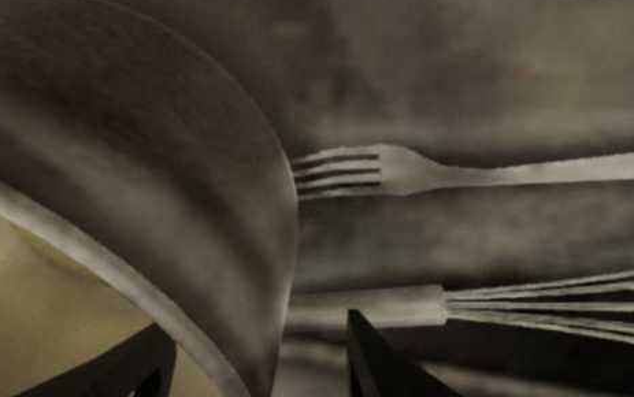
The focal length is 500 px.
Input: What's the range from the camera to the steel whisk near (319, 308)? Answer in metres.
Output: It's 0.242m away.
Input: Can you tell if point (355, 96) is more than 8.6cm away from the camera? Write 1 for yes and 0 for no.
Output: 1
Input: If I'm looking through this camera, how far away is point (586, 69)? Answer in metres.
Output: Looks like 0.183m.
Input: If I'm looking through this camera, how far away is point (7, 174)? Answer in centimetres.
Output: Point (7, 174) sits about 8.6cm away.
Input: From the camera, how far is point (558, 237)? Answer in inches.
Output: That's 8.7in.
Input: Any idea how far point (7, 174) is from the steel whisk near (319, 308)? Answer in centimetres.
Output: The distance is about 17.5cm.
